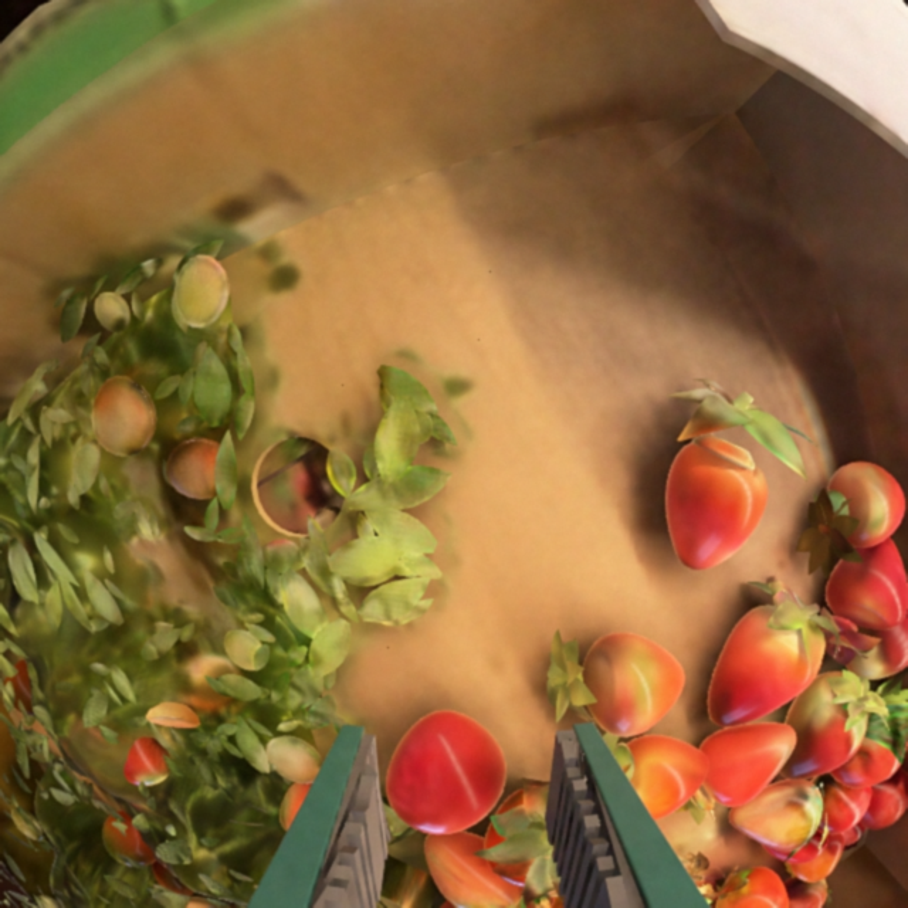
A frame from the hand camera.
<question>I need the approach-axis distance from the fingertips to the green leafy sprig at pixel 407,410. Use mm.</question>
<answer>18 mm</answer>
<question>Find: distance between gripper tips and the surface at 754,78.
(1) 360 mm
(2) 729 mm
(3) 178 mm</question>
<answer>3</answer>
<question>what move, relative to the hand itself, reaches the surface at 464,389
(1) 0 mm to the left, 74 mm up, 28 mm forward
(2) 0 mm to the left, 74 mm down, 28 mm forward</question>
<answer>1</answer>
<question>Move the end effector until it points at the green leafy sprig at pixel 407,410 — how far in each direction, sideways and vertical?
(1) 11 mm to the left, 69 mm up
(2) 11 mm to the left, 69 mm down</question>
<answer>1</answer>
<question>How far away is the surface at 202,285 from the hand's fingertips?
(1) 520 mm
(2) 110 mm
(3) 239 mm</question>
<answer>2</answer>
